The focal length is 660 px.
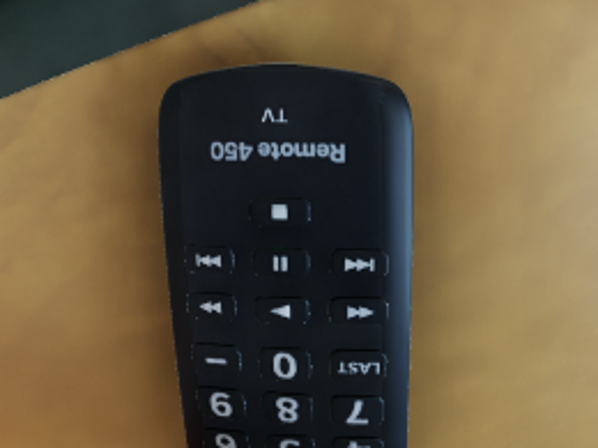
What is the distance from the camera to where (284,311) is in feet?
0.42

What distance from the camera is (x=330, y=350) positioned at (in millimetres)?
129

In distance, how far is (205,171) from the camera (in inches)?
4.90

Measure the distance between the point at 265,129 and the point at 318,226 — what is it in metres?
0.02

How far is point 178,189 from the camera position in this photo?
0.13 m

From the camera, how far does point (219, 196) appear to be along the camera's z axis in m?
0.12

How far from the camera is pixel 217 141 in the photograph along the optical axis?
12.3cm

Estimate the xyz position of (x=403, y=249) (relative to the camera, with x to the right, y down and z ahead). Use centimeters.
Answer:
(2.0, 0.5, 12.4)

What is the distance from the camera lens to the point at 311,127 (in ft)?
0.39

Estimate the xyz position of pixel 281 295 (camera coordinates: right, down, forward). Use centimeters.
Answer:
(-0.3, 1.4, 12.8)

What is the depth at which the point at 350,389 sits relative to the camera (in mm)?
131

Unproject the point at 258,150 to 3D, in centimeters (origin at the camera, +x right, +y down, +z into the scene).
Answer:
(-0.8, -1.4, 12.2)

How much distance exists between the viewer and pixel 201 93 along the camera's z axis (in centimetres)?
12.1
